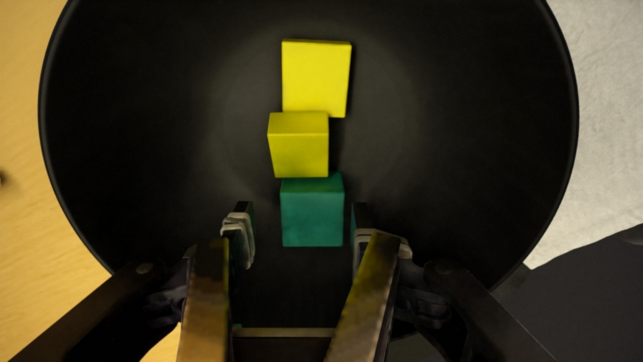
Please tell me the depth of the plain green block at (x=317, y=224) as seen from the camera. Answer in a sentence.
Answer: From where the picture was taken, the plain green block at (x=317, y=224) is about 16.2 centimeters away.
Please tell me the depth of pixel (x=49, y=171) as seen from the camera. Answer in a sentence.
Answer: From where the picture was taken, pixel (x=49, y=171) is about 10.4 centimeters away.
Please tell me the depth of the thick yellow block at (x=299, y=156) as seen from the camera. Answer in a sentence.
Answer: From where the picture was taken, the thick yellow block at (x=299, y=156) is about 15.1 centimeters away.
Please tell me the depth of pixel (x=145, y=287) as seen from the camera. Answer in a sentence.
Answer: From where the picture was taken, pixel (x=145, y=287) is about 10.3 centimeters away.
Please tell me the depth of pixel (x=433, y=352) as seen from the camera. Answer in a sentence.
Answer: From where the picture was taken, pixel (x=433, y=352) is about 175.2 centimeters away.
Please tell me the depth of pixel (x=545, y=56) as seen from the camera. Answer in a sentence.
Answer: From where the picture was taken, pixel (x=545, y=56) is about 9.3 centimeters away.
